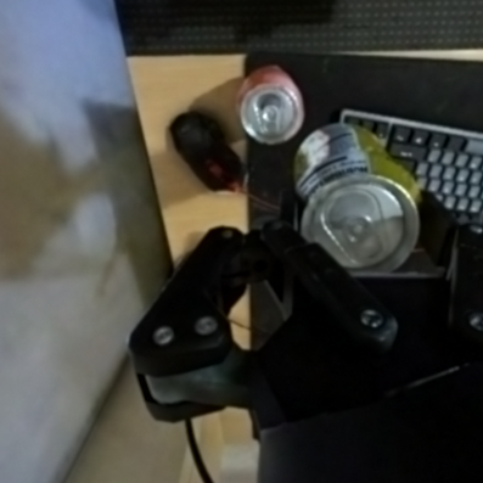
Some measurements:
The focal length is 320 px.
[request] Please estimate how far the black computer mouse @ (209, 144) lies ahead of the gripper tips along its pointing axis. Give it in cm.
[reply] 23.9 cm.
[request] Check whether the red soda can @ (265, 102) sits less than 10 cm away from the jaw tips. (yes/no)
[reply] No.
[request] Where does the black computer mouse @ (209, 144) sit, left or right, with respect to the gripper?
[reply] Left.
